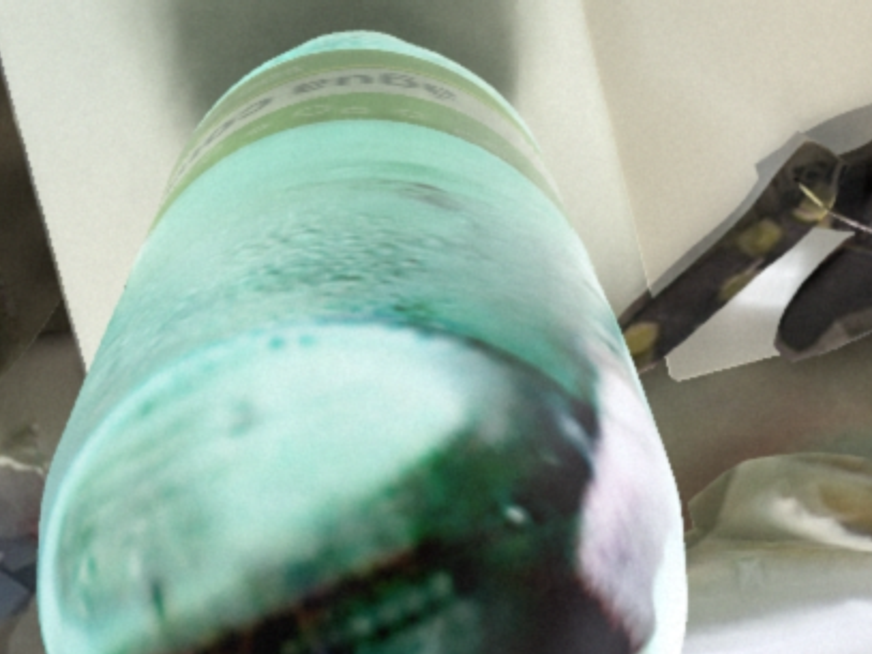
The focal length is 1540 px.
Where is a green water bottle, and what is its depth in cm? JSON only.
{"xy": [283, 543], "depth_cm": 12.3}
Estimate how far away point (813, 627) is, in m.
0.278
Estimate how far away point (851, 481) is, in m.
0.282
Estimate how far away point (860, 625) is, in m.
0.278
